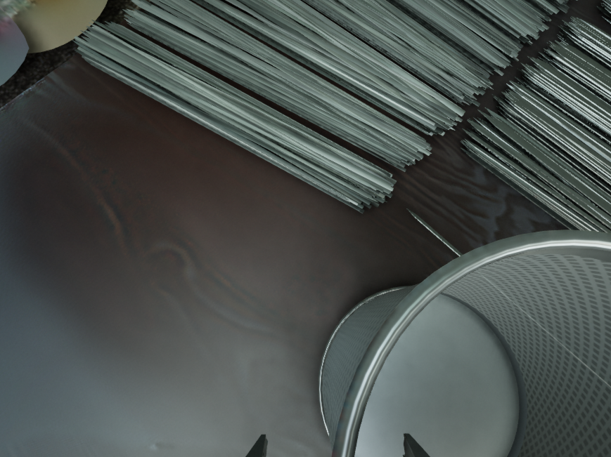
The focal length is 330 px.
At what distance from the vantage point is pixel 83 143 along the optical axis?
298 millimetres

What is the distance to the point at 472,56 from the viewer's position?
317 millimetres

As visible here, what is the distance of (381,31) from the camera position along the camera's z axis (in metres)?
0.311

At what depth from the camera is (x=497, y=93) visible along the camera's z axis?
12.20 inches

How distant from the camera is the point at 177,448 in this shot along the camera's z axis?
0.233 meters

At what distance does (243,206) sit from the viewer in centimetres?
28.1

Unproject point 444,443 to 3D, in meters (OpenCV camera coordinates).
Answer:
(0.099, 0.153, 0.231)

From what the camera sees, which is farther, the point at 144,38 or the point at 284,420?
the point at 144,38

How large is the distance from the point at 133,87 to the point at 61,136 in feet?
0.258

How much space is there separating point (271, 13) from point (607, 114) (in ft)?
1.044

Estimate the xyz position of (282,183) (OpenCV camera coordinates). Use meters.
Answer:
(-0.020, -0.039, 0.286)

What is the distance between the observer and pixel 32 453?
0.764 ft

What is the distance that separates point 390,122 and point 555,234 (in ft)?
0.671

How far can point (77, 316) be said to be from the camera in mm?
258

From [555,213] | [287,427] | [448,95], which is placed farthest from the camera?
[448,95]

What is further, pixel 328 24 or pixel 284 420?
pixel 328 24

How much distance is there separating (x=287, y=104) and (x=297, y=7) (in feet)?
0.342

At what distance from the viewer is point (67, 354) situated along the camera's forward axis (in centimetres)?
25.0

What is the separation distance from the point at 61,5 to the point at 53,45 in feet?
0.341

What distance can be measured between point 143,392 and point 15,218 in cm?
18.5

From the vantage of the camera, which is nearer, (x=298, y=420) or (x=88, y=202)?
(x=298, y=420)

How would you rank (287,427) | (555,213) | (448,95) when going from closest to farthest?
(287,427)
(555,213)
(448,95)

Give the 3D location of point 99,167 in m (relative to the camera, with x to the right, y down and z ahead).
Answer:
(-0.183, -0.054, 0.291)
